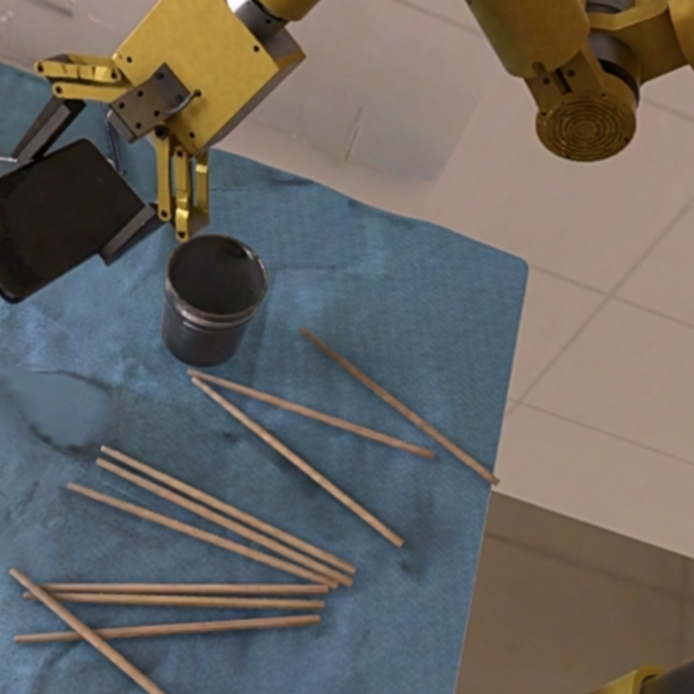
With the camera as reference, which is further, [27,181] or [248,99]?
[27,181]

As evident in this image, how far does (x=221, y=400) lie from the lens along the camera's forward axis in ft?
3.107

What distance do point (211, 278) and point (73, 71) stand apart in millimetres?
260

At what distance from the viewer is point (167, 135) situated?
0.735 metres

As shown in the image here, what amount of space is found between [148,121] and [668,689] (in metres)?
0.603

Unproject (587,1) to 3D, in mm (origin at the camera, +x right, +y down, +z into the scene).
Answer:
(183, -262, 817)

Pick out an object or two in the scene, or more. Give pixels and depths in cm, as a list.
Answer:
- dark grey cup (192, 331): 90.4 cm
- wooden chopstick (248, 624): 85.7 cm
- black smartphone (43, 239): 77.7 cm

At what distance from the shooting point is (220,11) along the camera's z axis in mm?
676

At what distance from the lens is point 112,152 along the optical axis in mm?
1035

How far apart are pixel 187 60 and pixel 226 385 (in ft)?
1.099

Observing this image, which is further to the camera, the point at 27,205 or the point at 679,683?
the point at 679,683

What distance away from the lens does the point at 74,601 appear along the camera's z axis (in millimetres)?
837

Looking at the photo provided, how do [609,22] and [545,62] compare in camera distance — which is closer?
[545,62]

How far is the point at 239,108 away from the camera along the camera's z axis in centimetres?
70.0

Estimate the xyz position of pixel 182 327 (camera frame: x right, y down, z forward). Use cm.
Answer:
(-13.6, -1.6, 90.7)

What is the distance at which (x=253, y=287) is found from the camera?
0.936 metres

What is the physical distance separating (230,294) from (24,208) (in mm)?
234

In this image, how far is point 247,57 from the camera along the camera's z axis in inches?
26.84
